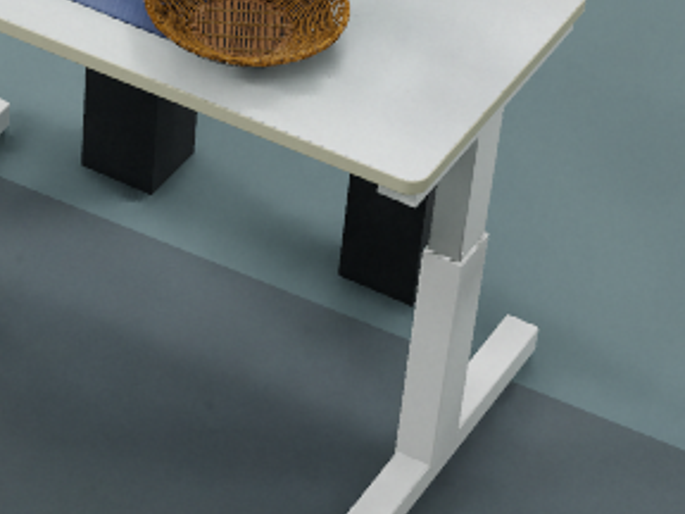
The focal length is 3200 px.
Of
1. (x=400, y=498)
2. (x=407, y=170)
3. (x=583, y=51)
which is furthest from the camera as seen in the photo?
(x=583, y=51)

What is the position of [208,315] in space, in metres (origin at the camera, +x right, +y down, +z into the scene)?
(-0.218, 0.095, 5.205)

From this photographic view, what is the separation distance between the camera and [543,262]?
17.653ft

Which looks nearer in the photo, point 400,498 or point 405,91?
point 405,91

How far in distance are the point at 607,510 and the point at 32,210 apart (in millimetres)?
1123

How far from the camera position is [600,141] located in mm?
5648

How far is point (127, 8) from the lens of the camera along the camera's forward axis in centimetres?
451.5

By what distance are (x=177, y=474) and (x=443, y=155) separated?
2.774ft

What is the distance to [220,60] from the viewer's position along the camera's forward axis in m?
4.368

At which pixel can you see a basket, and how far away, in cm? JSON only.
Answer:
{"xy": [250, 39], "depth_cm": 448.0}

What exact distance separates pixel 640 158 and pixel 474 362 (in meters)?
0.713

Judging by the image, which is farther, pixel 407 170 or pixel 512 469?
pixel 512 469

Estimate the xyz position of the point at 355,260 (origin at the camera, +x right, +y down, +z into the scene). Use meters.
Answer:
(0.022, 0.006, 5.268)

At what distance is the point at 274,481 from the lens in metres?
4.927

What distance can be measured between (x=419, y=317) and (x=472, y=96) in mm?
429

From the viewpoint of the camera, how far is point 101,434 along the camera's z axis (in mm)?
4973

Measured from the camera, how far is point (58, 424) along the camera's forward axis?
498.1 centimetres

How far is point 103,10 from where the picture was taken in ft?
14.790
